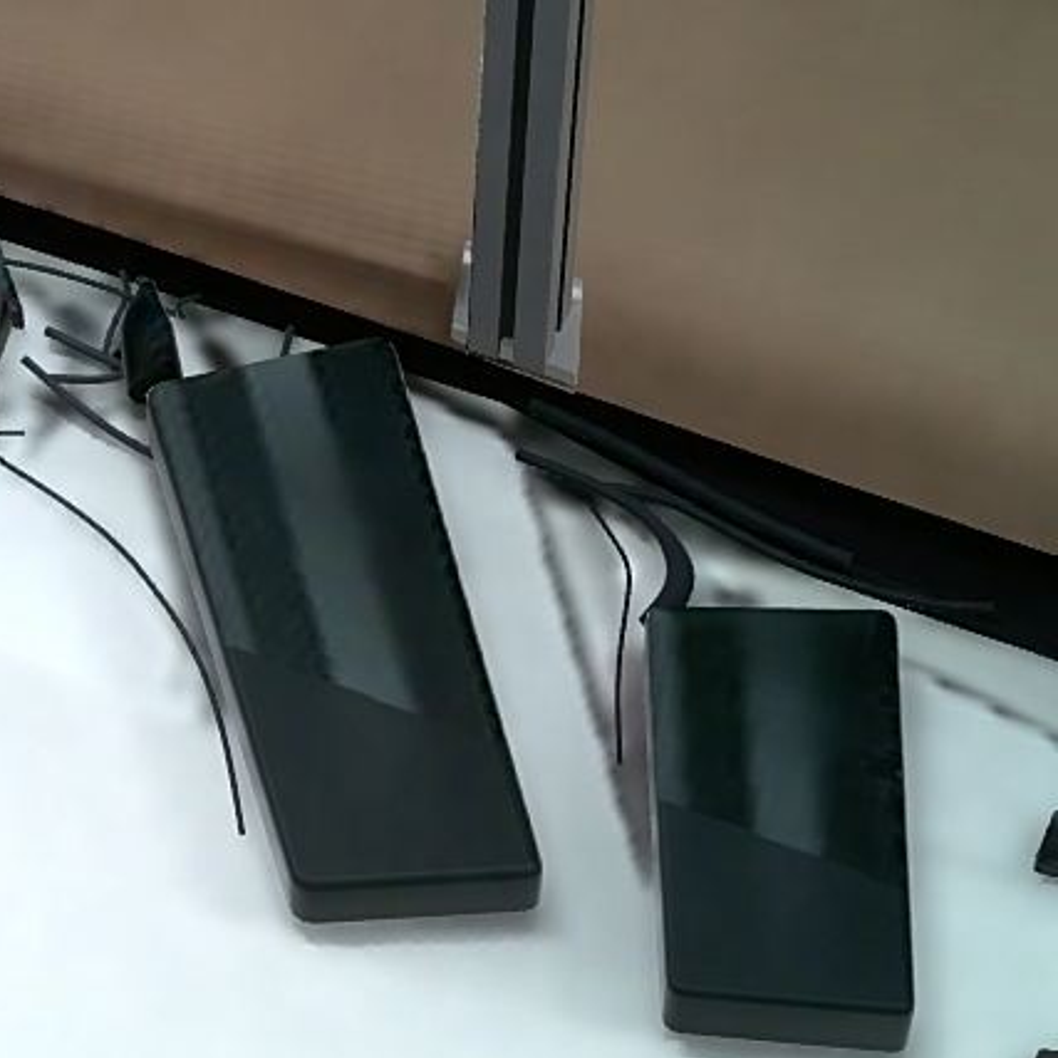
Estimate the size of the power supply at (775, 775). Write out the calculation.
Physical size ≈ 21.1 cm
Edge pixels: (768, 607), (788, 1042)
Apparent size = sqrt((788 - 768)^2 + (1042 - 607)^2) = 435 px
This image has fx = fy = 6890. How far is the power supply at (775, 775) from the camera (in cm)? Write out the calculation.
Depth = focal length * physical size / apparent size = 6890 * 21.1 / 435 = 334.2 cm
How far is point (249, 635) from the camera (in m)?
3.27
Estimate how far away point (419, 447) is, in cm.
330.8
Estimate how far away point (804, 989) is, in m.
3.17
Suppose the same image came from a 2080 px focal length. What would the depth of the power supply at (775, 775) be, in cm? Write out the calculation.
Depth = focal length * physical size / apparent size = 2080 * 21.1 / 435 = 100.9 cm
